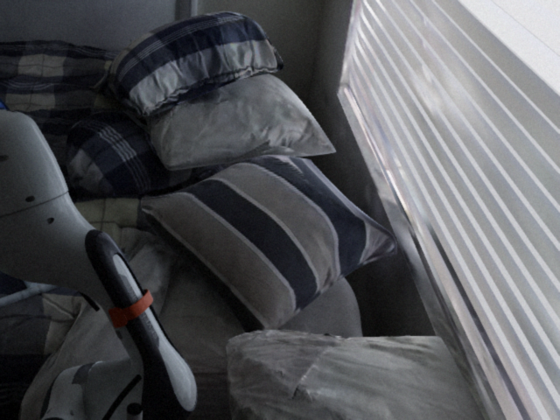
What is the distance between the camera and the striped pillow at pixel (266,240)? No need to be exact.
Maybe 1.3 m.

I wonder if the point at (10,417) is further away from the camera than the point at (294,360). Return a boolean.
True

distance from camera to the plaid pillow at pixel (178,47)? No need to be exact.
Looks like 1.7 m.

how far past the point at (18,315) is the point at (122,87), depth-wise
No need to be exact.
0.4 m more distance.

